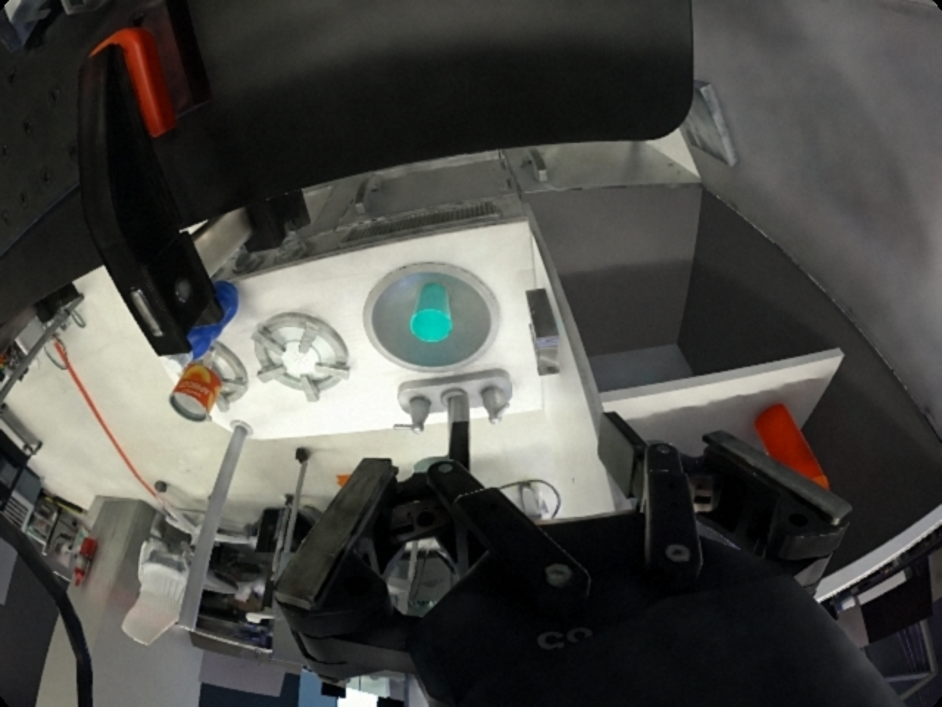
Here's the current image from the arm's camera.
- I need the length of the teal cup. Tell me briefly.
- Somewhere around 7.5 centimeters.
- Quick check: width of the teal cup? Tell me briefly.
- Close to 4.2 centimeters.
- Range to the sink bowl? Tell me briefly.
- Estimated at 50.6 centimeters.
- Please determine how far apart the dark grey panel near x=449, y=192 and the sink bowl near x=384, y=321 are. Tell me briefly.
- Somewhere around 19.3 centimeters.
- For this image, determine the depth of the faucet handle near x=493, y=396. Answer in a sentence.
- The camera is 52.2 centimeters from the faucet handle near x=493, y=396.
